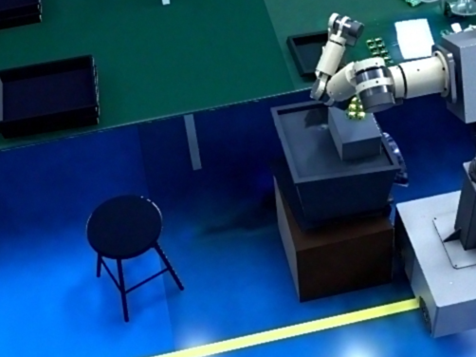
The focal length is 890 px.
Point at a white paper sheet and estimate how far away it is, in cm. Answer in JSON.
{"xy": [421, 39], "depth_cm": 374.6}
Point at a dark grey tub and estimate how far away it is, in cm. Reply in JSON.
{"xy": [349, 166], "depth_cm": 341.7}
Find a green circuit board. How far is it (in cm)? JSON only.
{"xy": [375, 51], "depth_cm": 369.0}
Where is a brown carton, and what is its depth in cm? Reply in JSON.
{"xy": [315, 272], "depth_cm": 364.4}
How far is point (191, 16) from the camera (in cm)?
393.3
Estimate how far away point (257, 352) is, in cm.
360.3
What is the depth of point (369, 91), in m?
2.919
